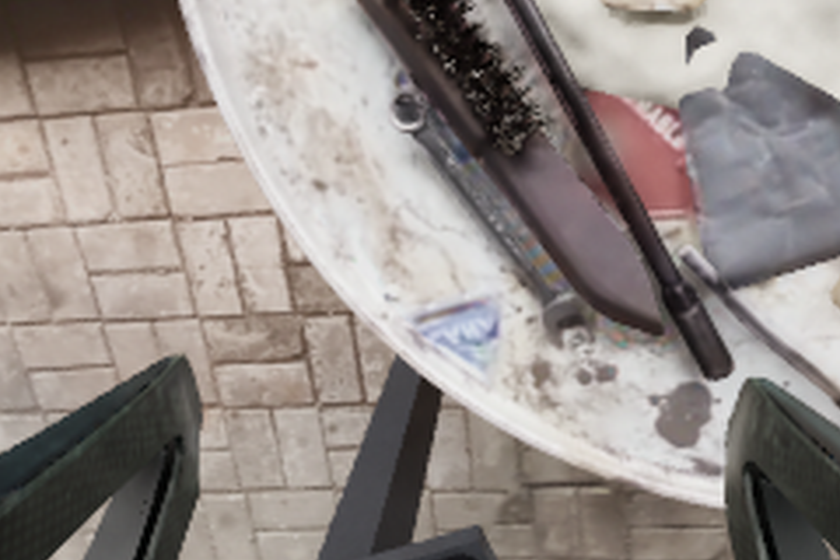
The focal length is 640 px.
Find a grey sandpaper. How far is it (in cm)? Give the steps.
Position in the image: (771, 124)
Edge pixels: (758, 52), (785, 272)
Span in the image = √((785 − 758)² + (272 − 52)²) = 222 px
Real span ≈ 9.3 cm
Distance from the camera = focal length × real span ÷ span in the image = 640 × 9.3 ÷ 222 = 26.8 cm
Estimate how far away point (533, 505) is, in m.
1.396
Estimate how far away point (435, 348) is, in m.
0.304
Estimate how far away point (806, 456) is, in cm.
7.7
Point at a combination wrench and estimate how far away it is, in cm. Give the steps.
Position in the image: (537, 288)
Edge pixels: (392, 98), (566, 328)
Span in the image = √((566 − 392)² + (328 − 98)²) = 288 px
Real span ≈ 12.8 cm
Distance from the camera = focal length × real span ÷ span in the image = 640 × 12.8 ÷ 288 = 28.4 cm
